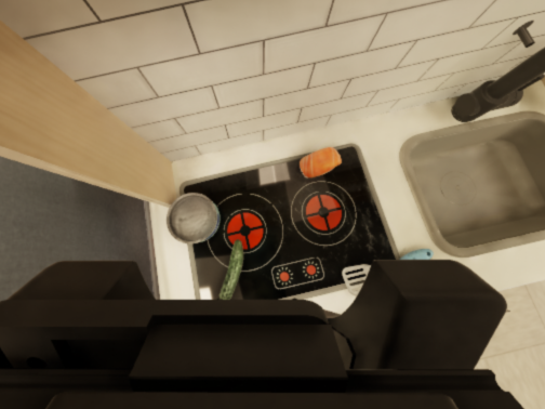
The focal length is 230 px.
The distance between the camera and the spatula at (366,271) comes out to 311 millimeters.
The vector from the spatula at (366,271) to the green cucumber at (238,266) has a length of 164 millimeters.
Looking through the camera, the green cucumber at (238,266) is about 298 millimeters away.
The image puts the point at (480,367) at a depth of 978 millimeters.
